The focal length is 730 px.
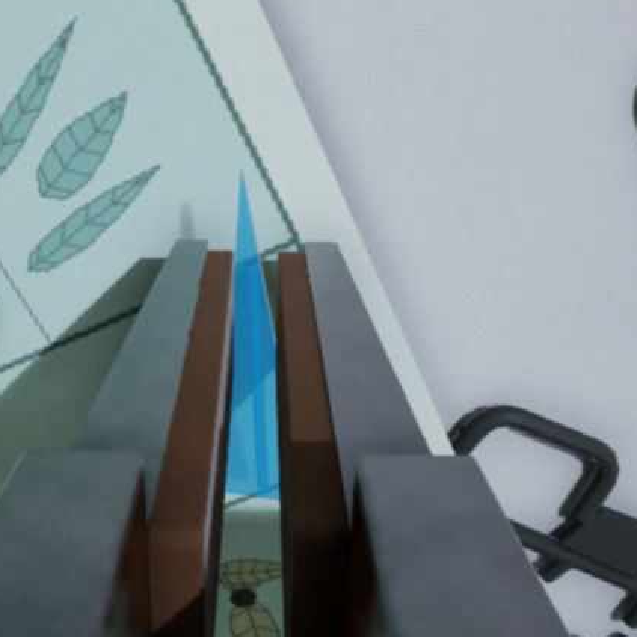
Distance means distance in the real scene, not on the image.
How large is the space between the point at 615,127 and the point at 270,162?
0.047 meters

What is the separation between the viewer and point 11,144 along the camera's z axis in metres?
0.089

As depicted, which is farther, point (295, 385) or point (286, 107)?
point (286, 107)

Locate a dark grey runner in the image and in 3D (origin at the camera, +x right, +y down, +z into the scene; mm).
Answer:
(581, 544), at (42, 36, 126)

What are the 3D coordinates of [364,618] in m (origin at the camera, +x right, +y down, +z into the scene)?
(0.002, 0.014, 0.035)

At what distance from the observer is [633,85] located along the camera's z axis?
0.320 feet

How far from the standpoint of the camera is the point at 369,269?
3.91 inches

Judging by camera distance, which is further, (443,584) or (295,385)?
(295,385)

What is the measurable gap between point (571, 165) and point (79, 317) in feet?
0.232

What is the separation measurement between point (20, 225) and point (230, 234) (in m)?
0.028

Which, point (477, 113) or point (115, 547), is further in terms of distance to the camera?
point (477, 113)

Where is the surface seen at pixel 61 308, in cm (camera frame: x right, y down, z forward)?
(-3.5, -0.1, 9.9)

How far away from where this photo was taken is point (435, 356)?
0.371 feet

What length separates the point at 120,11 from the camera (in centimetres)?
8.3

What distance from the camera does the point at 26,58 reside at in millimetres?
84

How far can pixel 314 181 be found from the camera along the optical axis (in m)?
0.094

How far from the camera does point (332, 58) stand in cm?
9.3
